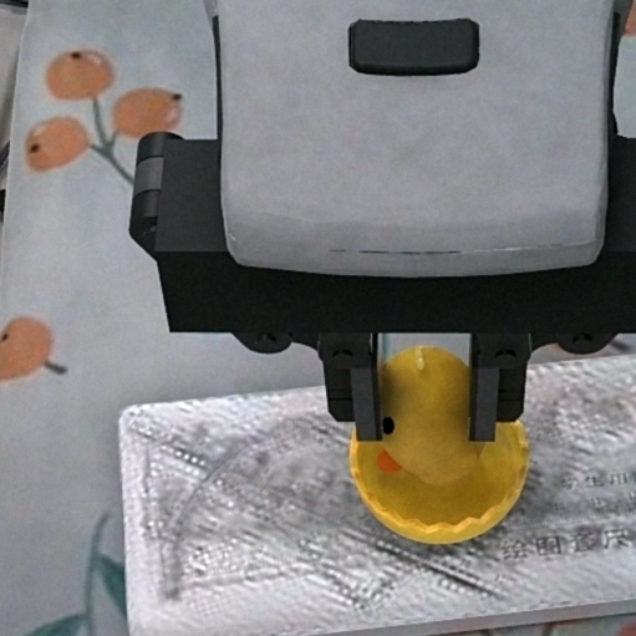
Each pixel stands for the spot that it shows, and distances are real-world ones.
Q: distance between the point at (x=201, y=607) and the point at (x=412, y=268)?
About 0.231 m.
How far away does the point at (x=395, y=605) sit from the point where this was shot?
About 0.569 m.
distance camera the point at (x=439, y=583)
About 0.573 m.
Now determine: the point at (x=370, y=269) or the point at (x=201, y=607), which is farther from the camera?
The point at (x=201, y=607).
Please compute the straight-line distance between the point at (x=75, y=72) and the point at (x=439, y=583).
About 0.217 m.
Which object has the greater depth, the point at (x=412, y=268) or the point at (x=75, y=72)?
The point at (x=75, y=72).
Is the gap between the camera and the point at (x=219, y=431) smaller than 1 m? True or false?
True.
